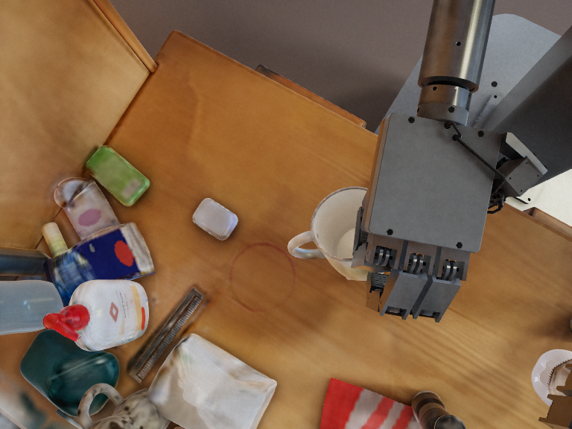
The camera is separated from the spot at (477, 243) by 38.3 cm.
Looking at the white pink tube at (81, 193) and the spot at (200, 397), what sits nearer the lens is the spot at (200, 397).
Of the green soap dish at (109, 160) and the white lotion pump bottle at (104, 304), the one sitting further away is the green soap dish.
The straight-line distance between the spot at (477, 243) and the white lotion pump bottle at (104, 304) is 38.9 cm.
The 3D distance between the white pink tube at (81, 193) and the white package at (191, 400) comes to 32.1 cm.
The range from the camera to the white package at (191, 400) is 53.6 cm.
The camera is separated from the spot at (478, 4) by 37.2 cm.
